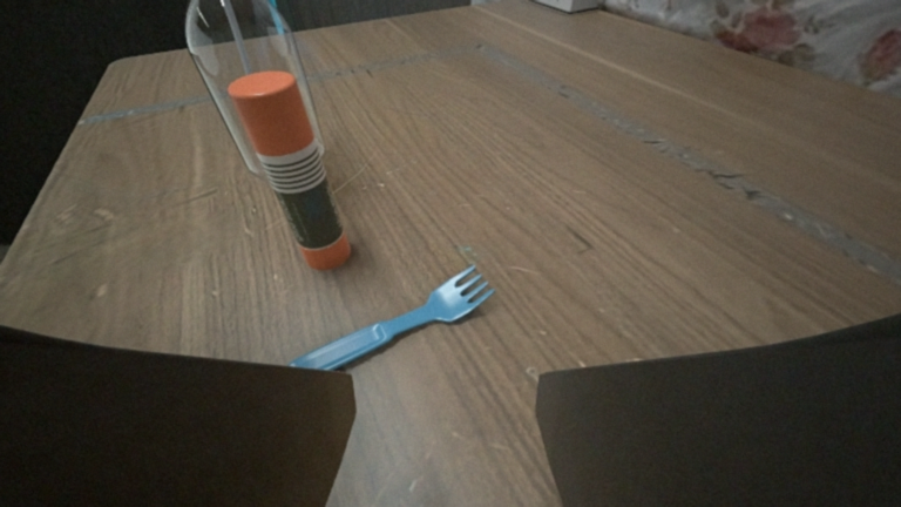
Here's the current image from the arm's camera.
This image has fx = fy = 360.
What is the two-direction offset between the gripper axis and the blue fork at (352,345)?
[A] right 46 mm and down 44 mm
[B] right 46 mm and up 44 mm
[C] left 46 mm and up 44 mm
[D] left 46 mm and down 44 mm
D
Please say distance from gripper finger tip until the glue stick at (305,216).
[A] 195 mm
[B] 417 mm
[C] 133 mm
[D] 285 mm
C
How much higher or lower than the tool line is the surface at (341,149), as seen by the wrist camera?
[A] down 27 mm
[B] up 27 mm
B
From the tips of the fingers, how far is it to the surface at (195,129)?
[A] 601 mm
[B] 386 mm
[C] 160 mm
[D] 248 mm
B
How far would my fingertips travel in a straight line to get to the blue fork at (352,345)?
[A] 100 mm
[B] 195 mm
A
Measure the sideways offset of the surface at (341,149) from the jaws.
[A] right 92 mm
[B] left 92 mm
B
